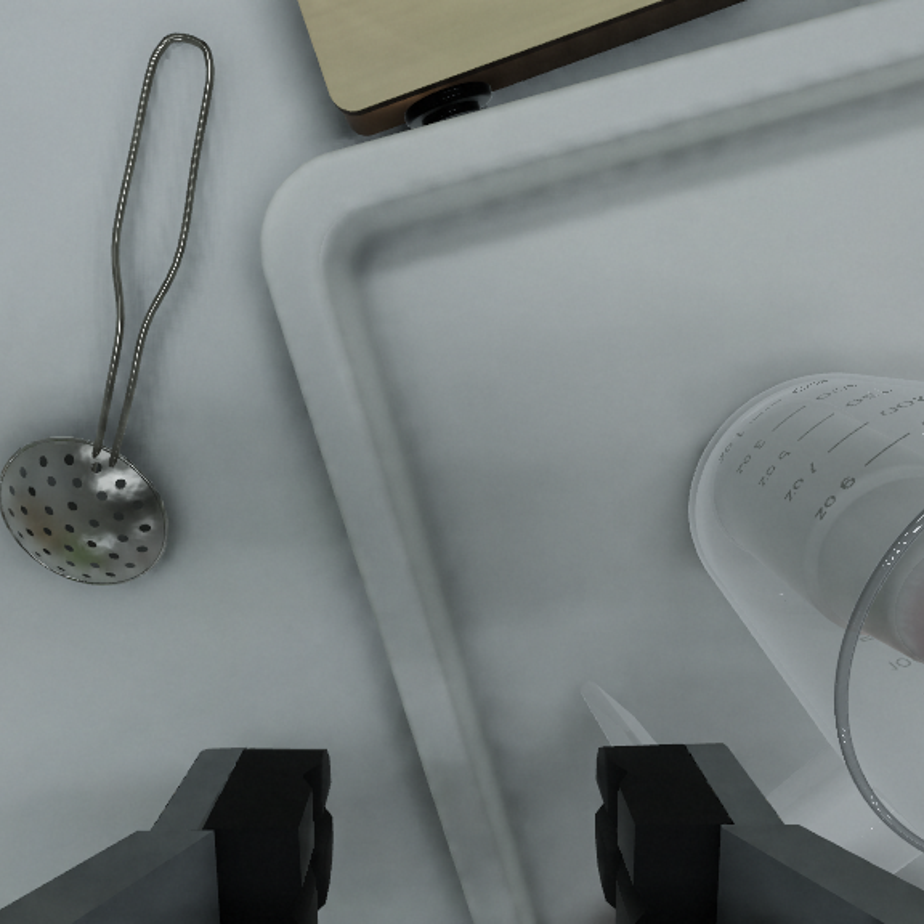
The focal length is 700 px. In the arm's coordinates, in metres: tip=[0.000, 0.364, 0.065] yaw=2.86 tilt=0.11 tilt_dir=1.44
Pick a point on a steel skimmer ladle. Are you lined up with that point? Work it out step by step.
Steel skimmer ladle: pixel (56, 449)
Going straight down, the gripper lands at: (447, 513)
Gap right in the image: about -0.102 m
Gap up in the image: about 0.022 m
Image right, in the arm's axes = (cos(yaw), sin(yaw)) = (cos(2.86), sin(2.86)) = (-0.961, 0.278)
Image up, in the arm's axes = (-sin(yaw), cos(yaw)) = (-0.278, -0.961)
Move = gap right * image right + gap up * image up = -0.102 * (-0.961, 0.278) + 0.022 * (-0.278, -0.961) = (0.092, -0.049) m
Target = tip + move = (0.000, 0.364) + (0.092, -0.049) = (0.092, 0.315) m
Distance to move = sqrt(0.092^2 + (-0.049)^2) = 0.104 m
Lined up (within 0.02 m)? 0.104 >= 0.02, so no
